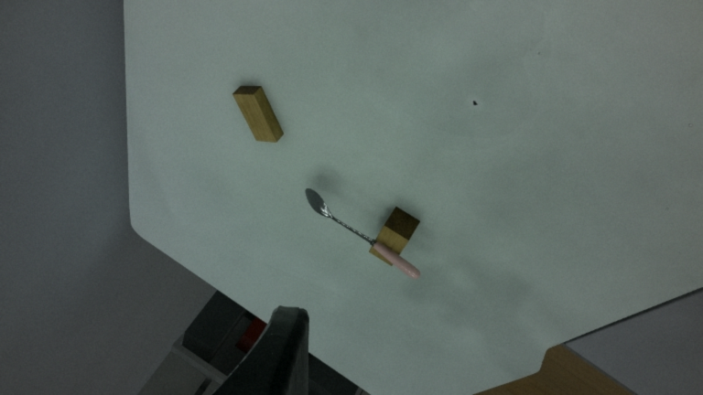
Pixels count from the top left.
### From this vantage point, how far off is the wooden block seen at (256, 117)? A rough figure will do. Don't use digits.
fifty-four centimetres

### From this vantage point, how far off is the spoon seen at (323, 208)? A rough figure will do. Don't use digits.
fifty-seven centimetres

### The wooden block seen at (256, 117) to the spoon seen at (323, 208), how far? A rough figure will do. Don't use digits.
eleven centimetres

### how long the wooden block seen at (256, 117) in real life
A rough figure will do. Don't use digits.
six centimetres

